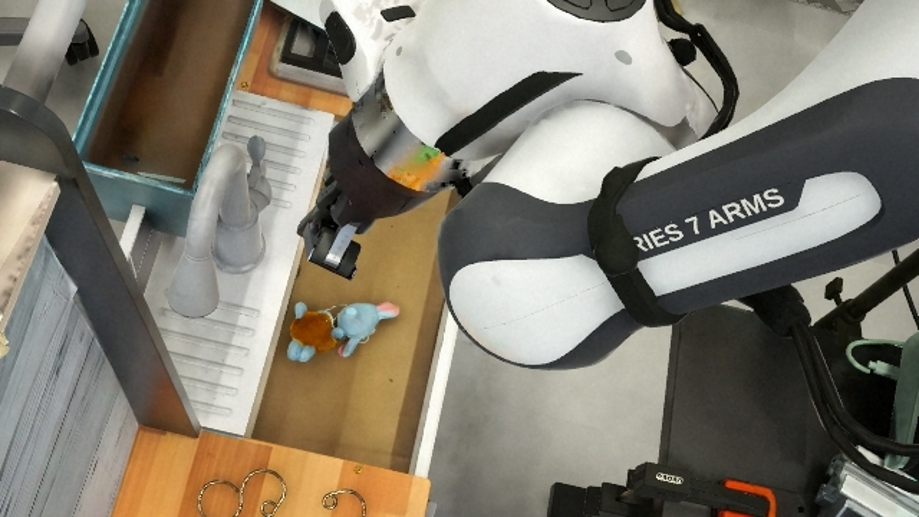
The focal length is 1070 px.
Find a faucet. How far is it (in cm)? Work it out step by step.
Position in the image: (201, 302)
Edges: (185, 317), (241, 149)
Apparent size = √((241 − 185)² + (317 − 149)²) = 177 px
True size ≈ 13.1 cm
Distance from the camera = focal length × true size / apparent size = 1070 × 13.1 / 177 = 79.2 cm
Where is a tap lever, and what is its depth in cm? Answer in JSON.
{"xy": [254, 180], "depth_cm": 91.7}
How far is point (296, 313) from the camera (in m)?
1.029
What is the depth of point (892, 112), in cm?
35.4
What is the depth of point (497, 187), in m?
0.487
